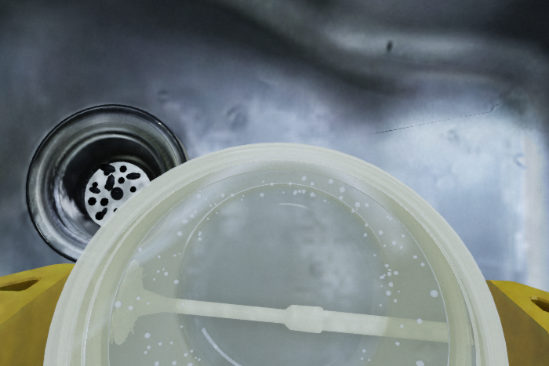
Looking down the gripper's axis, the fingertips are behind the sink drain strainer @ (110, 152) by twenty-four centimetres.
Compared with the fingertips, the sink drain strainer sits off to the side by fourteen centimetres to the left.
